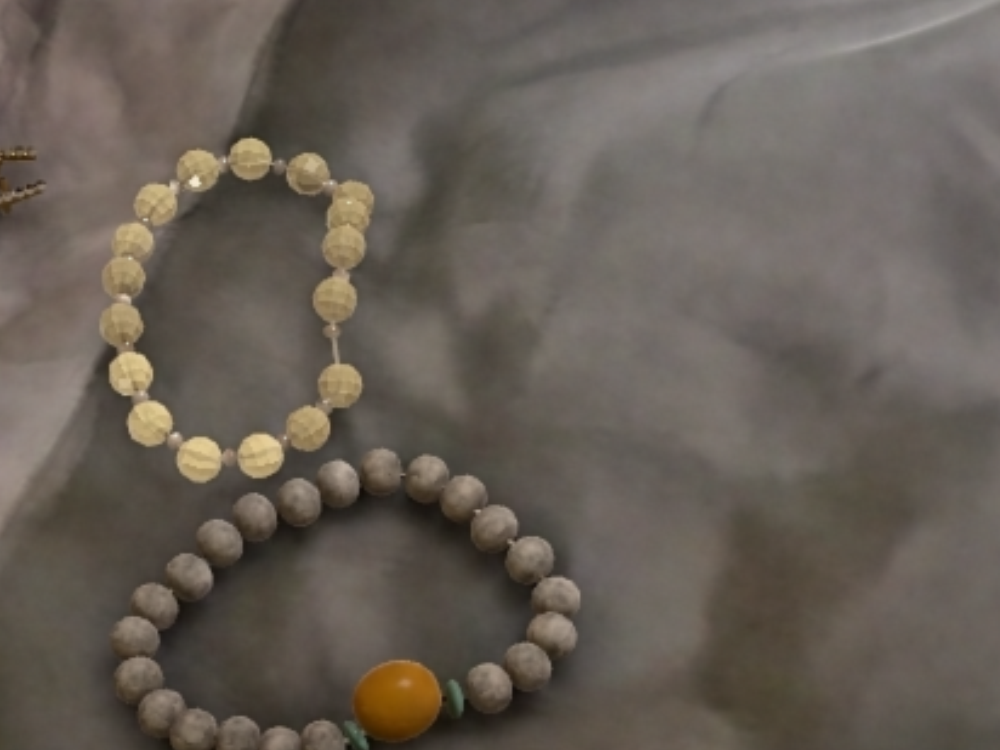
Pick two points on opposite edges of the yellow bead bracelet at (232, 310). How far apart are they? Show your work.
True size ≈ 4.1 cm
Opposite edges: (114, 303), (344, 318)
Size in pixels = √((344 - 114)² + (318 - 303)²) = 230 px
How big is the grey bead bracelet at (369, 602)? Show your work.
True size ≈ 7.5 cm
Opposite edges: (116, 690), (546, 541)
Size in pixels = √((546 - 116)² + (690 - 541)²) = 455 px
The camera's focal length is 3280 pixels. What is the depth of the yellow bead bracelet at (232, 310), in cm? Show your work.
Distance = focal length × true size / size in pixels = 3280 × 4.1 / 230 = 58.5 cm
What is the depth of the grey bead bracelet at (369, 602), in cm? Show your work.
Distance = focal length × true size / size in pixels = 3280 × 7.5 / 455 = 54.1 cm
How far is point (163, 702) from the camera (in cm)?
53.3
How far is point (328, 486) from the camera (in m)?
0.560
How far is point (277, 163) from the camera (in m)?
0.603
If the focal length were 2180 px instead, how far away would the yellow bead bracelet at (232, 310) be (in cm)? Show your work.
Distance = focal length × true size / size in pixels = 2180 × 4.1 / 230 = 38.9 cm
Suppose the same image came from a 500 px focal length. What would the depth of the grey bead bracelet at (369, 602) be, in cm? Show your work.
Distance = focal length × true size / size in pixels = 500 × 7.5 / 455 = 8.2 cm
